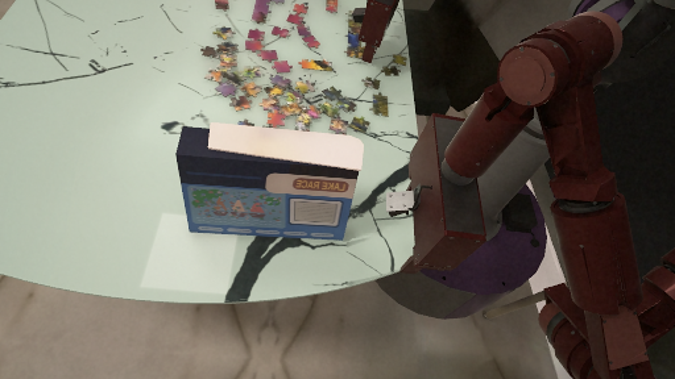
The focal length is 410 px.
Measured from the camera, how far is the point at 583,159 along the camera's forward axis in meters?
0.347

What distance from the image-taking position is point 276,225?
1.943 feet

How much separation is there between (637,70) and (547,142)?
20.42 inches

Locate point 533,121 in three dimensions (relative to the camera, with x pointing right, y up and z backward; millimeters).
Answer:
(429, 149, -893)

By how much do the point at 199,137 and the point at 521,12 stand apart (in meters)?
1.013

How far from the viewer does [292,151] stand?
0.485 metres

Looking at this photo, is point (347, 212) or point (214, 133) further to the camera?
point (347, 212)

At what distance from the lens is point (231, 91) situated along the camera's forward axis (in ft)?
2.503

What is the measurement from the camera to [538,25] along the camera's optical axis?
3.534 ft

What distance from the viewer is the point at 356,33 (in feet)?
3.027

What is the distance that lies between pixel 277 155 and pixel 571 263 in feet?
1.064

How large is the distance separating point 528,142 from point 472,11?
1.786 ft

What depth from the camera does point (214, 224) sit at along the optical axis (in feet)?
1.914

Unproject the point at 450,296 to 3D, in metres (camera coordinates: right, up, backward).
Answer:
(0.324, -0.309, -1.171)

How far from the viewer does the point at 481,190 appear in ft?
3.517

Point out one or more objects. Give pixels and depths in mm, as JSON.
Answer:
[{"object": "blue cardboard box", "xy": [285, 194], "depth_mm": 528}]

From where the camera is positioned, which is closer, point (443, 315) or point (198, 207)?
point (198, 207)

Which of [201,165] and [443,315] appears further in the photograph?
[443,315]
